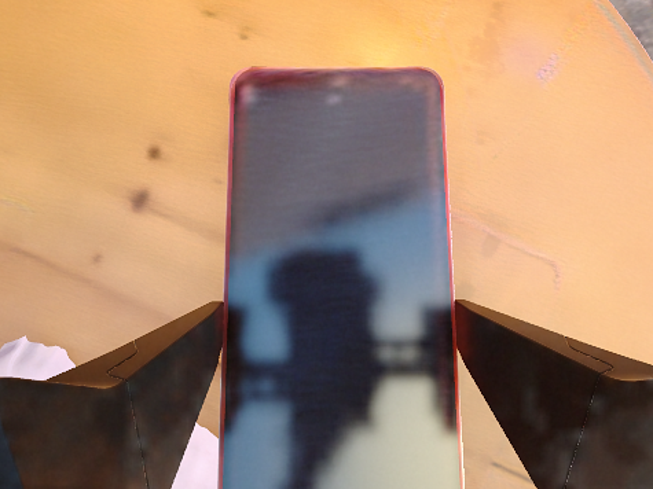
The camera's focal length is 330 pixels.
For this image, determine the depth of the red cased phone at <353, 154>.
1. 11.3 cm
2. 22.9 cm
1
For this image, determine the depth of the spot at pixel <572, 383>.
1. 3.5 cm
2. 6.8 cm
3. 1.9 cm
2
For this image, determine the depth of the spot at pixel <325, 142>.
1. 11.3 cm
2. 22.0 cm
1
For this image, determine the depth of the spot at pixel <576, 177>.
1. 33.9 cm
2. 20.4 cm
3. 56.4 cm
2
